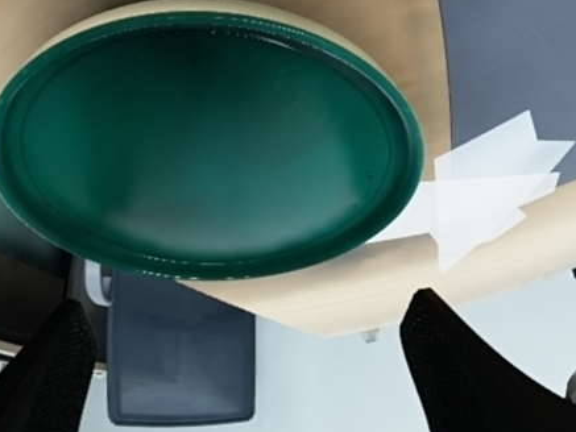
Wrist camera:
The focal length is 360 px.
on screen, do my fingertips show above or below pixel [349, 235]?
Below.
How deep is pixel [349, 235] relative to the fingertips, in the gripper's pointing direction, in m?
0.006m.
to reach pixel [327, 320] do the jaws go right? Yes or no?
Yes.
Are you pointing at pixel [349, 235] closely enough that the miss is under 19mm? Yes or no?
No.
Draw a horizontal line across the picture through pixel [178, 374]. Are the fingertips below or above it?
Above.
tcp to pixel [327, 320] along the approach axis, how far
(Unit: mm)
75mm.
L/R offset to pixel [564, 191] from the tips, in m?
Right: 0.109m.
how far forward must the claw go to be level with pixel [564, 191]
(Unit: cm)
0.6cm.
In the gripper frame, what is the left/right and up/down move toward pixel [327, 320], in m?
Right: 0.052m; down: 0.102m.
